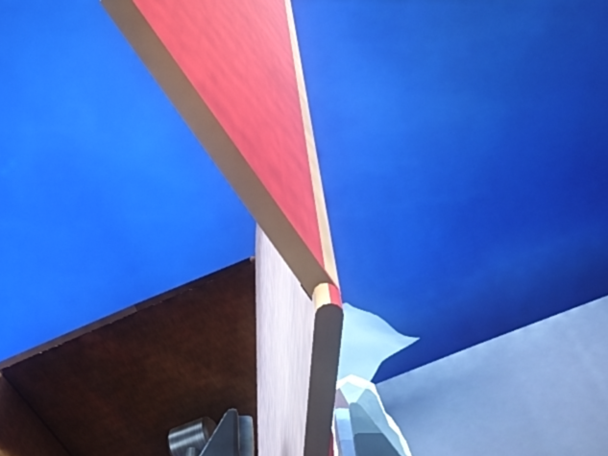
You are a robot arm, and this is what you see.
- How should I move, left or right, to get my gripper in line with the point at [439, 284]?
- right
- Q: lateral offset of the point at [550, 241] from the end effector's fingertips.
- 0.150 meters right
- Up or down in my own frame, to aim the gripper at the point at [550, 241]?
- down
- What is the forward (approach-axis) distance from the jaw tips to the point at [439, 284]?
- around 0.300 meters
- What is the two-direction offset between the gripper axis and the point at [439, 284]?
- 0.095 meters right and 0.160 meters down
